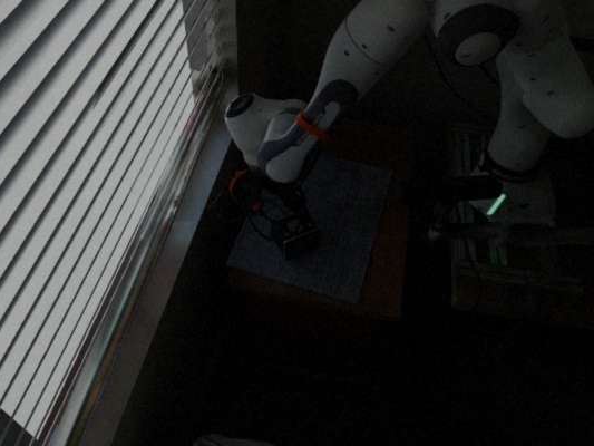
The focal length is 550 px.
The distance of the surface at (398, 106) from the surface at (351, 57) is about 1.1 m.
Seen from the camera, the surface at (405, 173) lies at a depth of 1.6 m.
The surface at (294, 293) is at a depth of 1.3 m.
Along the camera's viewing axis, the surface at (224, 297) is 1.8 m out.
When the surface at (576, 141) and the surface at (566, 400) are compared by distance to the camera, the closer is the surface at (576, 141).
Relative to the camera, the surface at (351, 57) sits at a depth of 0.9 m.
